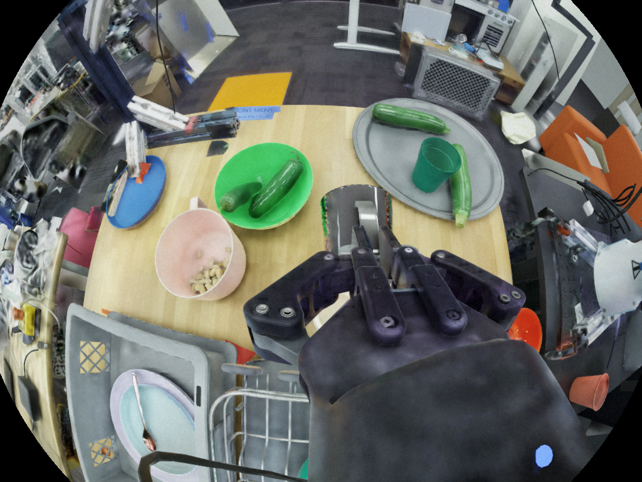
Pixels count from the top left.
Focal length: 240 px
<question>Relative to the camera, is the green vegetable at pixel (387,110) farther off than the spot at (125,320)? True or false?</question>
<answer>True</answer>
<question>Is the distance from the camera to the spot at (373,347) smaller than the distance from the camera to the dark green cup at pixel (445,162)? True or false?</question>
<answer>True</answer>
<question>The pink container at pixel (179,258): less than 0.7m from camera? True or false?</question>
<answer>True</answer>
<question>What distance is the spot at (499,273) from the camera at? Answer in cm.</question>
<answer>About 35.9cm</answer>
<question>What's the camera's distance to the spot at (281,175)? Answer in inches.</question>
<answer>About 13.8in</answer>
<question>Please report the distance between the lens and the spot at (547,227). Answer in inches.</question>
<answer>About 14.0in</answer>
